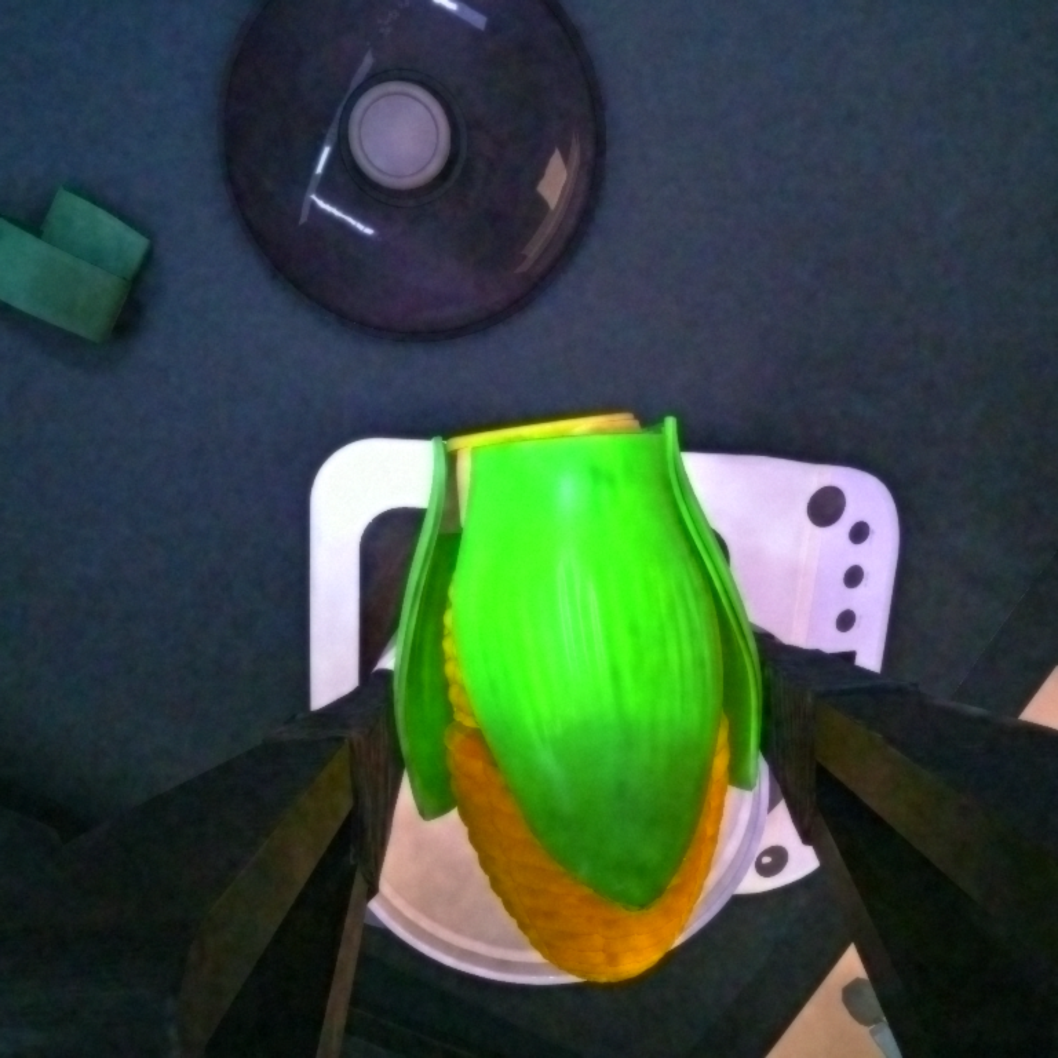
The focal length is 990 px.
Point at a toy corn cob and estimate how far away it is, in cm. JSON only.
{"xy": [633, 695], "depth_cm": 11.7}
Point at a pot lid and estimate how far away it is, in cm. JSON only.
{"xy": [436, 208], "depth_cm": 29.0}
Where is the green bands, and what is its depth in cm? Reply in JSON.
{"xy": [59, 274], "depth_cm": 27.9}
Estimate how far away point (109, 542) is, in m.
0.332
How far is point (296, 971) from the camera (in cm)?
11.6
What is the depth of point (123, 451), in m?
0.322
